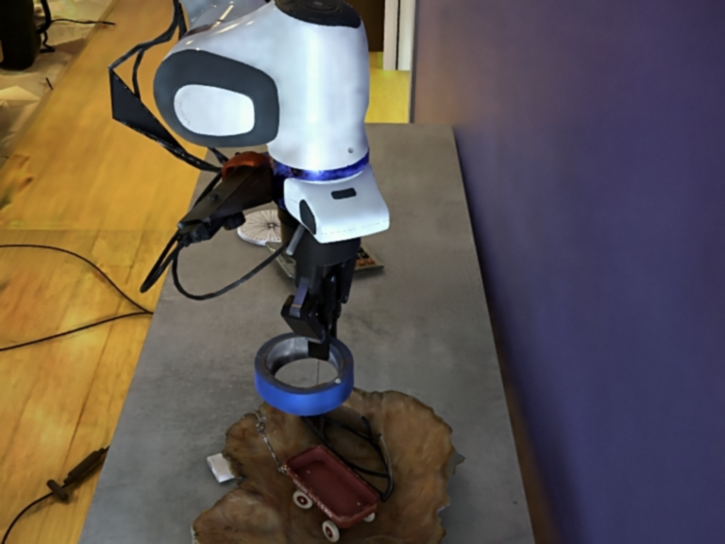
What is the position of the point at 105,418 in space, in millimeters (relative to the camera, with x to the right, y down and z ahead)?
(-594, 339, 2306)

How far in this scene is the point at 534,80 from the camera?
1150 mm

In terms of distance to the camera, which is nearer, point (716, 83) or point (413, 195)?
point (716, 83)

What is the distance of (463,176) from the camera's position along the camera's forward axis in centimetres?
175.1

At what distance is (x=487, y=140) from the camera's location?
1.491 meters

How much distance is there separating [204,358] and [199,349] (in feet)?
0.065

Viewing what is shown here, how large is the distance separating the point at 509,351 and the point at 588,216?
431mm

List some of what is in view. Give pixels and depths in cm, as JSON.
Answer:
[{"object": "blue tape roll", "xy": [291, 402], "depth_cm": 92.5}]

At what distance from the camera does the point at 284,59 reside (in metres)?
0.791

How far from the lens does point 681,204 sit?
67.4 cm

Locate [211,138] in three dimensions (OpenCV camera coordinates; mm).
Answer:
(-124, -110, 822)

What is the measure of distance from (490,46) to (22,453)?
1394 millimetres

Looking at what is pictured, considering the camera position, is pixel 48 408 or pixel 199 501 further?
pixel 48 408

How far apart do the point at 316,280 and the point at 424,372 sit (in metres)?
0.349

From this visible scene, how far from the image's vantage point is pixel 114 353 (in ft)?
8.294

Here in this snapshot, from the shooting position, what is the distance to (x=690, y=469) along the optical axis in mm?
658

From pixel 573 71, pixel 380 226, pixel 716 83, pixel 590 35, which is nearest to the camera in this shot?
pixel 716 83

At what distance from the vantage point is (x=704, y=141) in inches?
24.87
